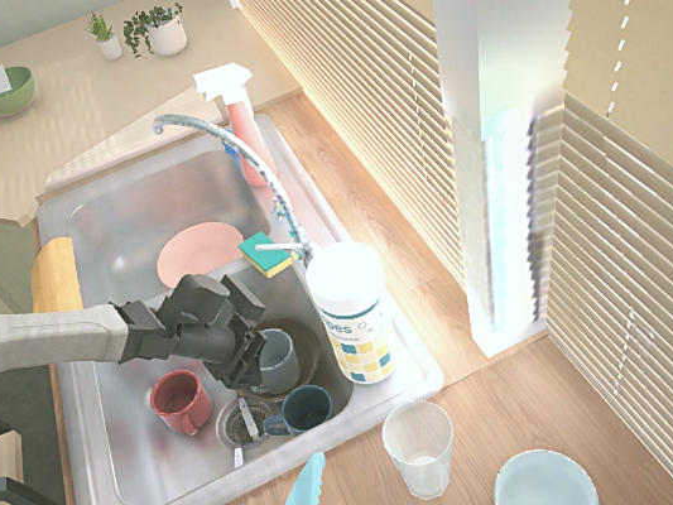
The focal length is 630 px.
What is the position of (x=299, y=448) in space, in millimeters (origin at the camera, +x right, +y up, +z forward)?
(-52, -277, 884)

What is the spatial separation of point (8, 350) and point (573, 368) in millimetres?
741

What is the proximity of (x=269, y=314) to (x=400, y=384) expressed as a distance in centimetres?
40.0

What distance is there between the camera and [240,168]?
134.5cm

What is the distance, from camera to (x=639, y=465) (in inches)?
31.19

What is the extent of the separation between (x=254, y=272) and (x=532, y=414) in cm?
55.0

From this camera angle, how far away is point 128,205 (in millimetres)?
1415

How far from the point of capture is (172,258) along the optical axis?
4.744ft

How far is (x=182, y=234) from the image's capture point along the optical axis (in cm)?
147.1

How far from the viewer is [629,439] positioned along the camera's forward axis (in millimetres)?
816

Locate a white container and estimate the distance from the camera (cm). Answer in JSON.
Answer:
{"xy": [356, 282], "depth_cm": 79.0}

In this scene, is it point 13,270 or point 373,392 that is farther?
point 13,270

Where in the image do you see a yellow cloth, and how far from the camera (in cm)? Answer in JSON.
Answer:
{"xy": [53, 293], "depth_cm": 118.4}

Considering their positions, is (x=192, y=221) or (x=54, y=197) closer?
(x=54, y=197)

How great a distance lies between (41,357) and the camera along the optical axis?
75.5 cm

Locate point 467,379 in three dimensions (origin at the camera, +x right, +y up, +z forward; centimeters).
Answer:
(19.3, -18.7, 91.9)

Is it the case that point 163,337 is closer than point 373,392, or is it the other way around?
point 163,337

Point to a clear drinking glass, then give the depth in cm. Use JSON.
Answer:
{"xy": [413, 434], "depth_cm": 81.0}

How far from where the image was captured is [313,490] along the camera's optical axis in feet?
2.34

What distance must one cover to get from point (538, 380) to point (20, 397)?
1962 millimetres

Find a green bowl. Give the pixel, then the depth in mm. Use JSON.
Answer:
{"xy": [13, 89], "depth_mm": 1716}
